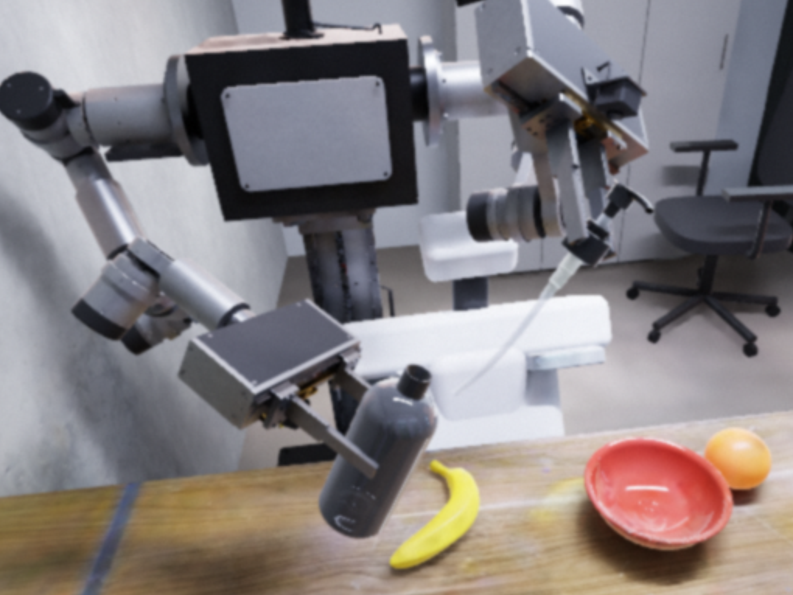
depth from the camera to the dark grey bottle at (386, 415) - 50.3 centimetres
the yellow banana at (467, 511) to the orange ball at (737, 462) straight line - 33.2 centimetres
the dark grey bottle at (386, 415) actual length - 17.0 centimetres
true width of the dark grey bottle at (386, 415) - 6.8 centimetres
